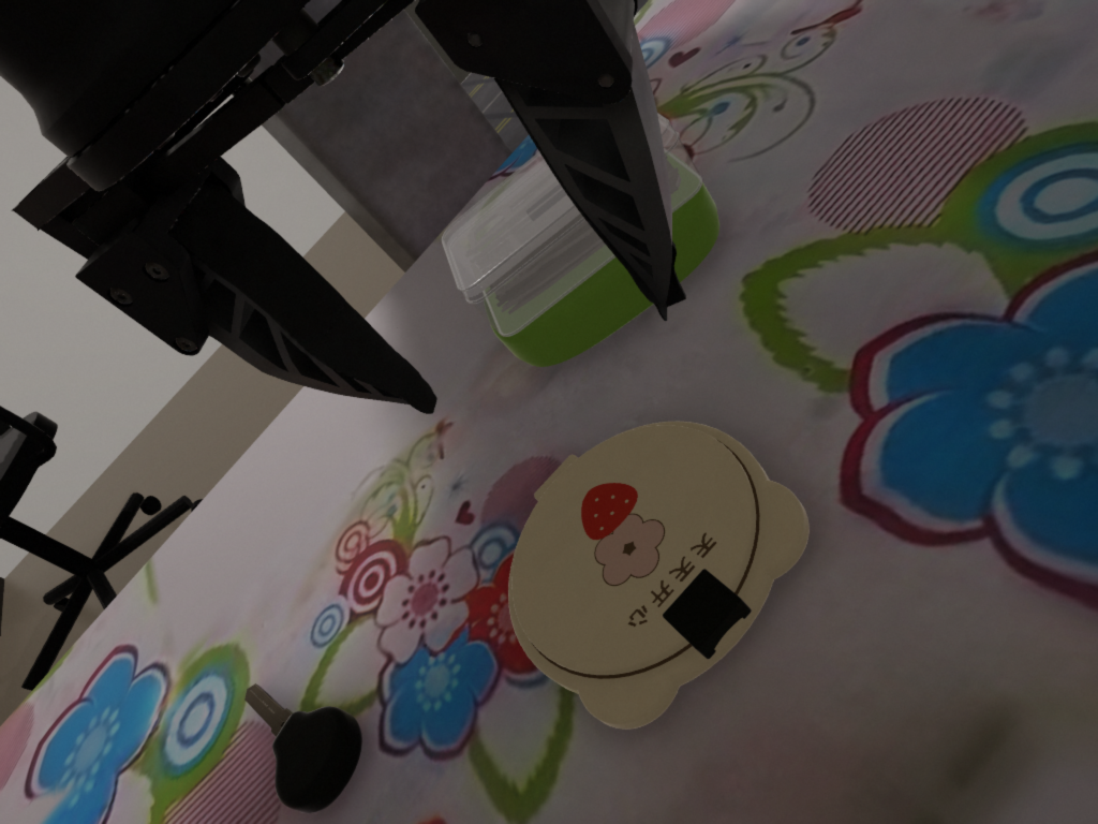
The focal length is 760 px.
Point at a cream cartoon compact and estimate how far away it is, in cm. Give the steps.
Position in the image: (677, 557)
Opposite edges: (540, 670), (746, 448)
Apparent size = sqrt((746 - 540)^2 + (670 - 448)^2) = 303 px
Real size: about 7.7 cm
Depth = focal length * real size / apparent size = 760 * 7.7 / 303 = 19.3 cm
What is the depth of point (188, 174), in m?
0.170
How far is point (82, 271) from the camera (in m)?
0.175
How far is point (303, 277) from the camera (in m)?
0.204
